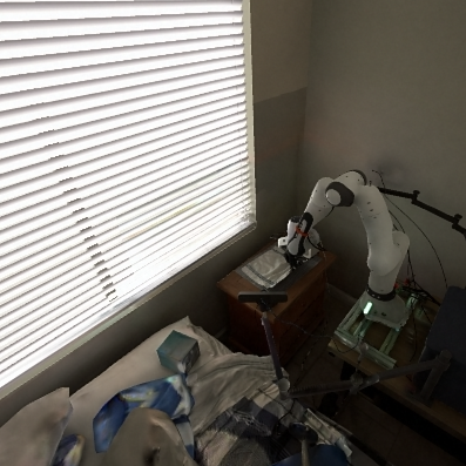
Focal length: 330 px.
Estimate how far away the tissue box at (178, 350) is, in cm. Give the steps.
Physical size ≈ 15.6 cm
Opposite edges: (167, 368), (188, 336)
Apparent size = √((188 - 167)² + (368 - 336)²) = 38 px
Distance from the camera = focal length × physical size / apparent size = 330 × 15.6 / 38 = 135.5 cm
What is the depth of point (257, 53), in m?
1.591
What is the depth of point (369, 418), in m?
1.900
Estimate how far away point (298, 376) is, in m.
2.100
